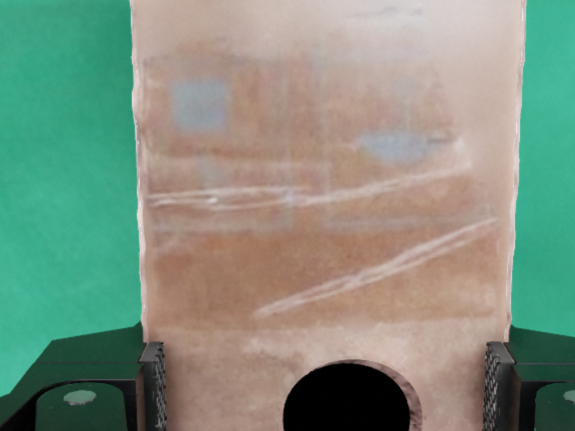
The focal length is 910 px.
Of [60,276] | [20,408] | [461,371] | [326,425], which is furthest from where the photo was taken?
[60,276]

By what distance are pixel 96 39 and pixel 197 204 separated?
0.867 feet

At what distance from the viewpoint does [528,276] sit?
38.9 centimetres

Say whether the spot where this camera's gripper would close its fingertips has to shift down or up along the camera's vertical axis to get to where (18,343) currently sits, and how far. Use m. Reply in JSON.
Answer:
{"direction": "down", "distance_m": 0.034}

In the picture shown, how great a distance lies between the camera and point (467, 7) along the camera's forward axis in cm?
11.8

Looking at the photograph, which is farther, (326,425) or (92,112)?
(92,112)

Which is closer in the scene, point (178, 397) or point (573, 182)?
point (178, 397)

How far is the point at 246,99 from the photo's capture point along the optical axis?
12.0cm

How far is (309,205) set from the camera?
0.123 m

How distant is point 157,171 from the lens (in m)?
0.123

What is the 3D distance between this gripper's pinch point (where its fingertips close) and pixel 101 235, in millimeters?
242

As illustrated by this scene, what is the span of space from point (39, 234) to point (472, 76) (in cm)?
29.9

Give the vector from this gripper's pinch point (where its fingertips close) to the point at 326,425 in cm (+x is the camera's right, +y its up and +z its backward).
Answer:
(0.2, -1.8, -0.9)

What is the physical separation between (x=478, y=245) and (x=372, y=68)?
0.028 m

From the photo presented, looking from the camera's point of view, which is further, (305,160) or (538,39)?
(538,39)

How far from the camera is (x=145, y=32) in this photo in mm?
119

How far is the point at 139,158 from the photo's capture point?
122 mm

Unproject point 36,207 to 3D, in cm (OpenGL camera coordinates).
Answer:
(-10.6, 0.4, -38.5)

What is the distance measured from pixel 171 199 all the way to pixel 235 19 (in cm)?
2.5

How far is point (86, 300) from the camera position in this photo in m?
0.393

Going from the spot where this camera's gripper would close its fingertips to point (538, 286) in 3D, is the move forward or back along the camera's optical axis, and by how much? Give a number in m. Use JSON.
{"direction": "forward", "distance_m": 0.230}

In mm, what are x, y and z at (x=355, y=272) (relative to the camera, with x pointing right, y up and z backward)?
(9, -8, -125)

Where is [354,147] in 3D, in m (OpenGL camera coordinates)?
(0.009, 0.009, -0.122)

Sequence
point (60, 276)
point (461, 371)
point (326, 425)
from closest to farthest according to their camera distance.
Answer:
point (461, 371) → point (326, 425) → point (60, 276)

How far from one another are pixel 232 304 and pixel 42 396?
29 millimetres

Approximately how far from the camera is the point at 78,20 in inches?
14.51

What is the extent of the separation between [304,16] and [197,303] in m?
0.042
